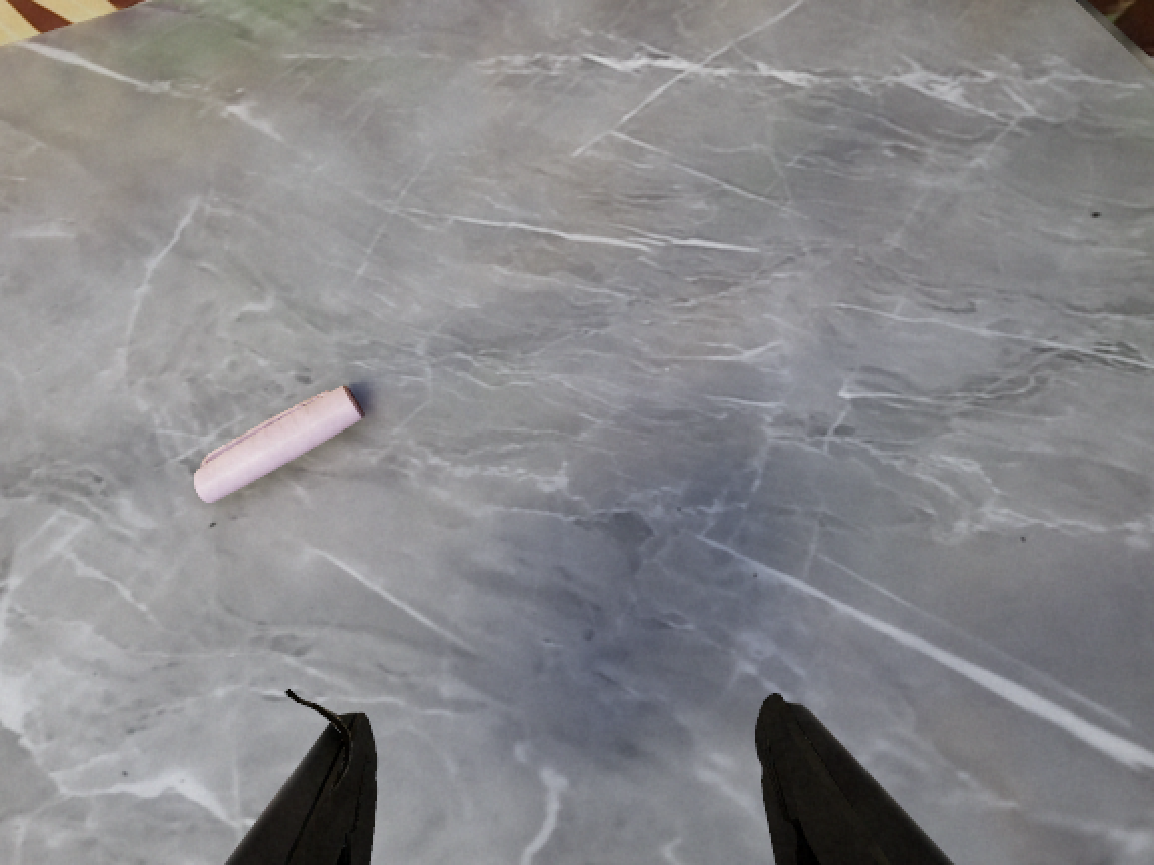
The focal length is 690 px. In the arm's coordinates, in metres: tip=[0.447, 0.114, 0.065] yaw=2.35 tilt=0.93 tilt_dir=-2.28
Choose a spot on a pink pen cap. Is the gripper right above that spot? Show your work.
Pink pen cap: pixel (233, 457)
Going straight down, the gripper lands at: (600, 758)
Offset right in the picture ≈ -0.117 m
Offset up in the picture ≈ 0.094 m
Picture right, in the arm's axes = (cos(yaw), sin(yaw)) = (cos(2.35), sin(2.35)) = (-0.703, 0.711)
Picture up, in the arm's axes = (-sin(yaw), cos(yaw)) = (-0.711, -0.703)
Move = offset right × picture right + offset up × picture up = -0.117 × (-0.703, 0.711) + 0.094 × (-0.711, -0.703) = (0.015, -0.149) m
Goal = tip + move = (0.447, 0.114) + (0.015, -0.149) = (0.462, -0.035) m
Length of the move = √(0.015² + (-0.149)²) = 0.150 m
Lined up (within 0.02 m)? 0.150 ≥ 0.02, so no
